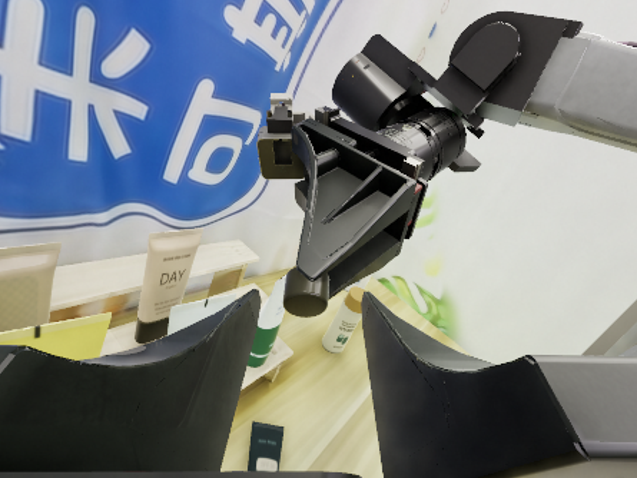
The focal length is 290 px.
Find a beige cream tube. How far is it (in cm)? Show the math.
Pixel: (173, 268)
Edges: (144, 271), (188, 277)
Apparent size = √((188 - 144)² + (277 - 271)²) = 44 px
True size ≈ 3.6 cm
Distance = focal length · true size / apparent size = 290 · 3.6 / 44 = 23.7 cm
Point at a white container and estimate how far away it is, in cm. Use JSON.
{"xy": [342, 325], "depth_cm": 44.6}
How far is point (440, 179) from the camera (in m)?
0.661
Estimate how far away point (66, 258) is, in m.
0.287
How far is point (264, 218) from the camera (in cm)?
51.1
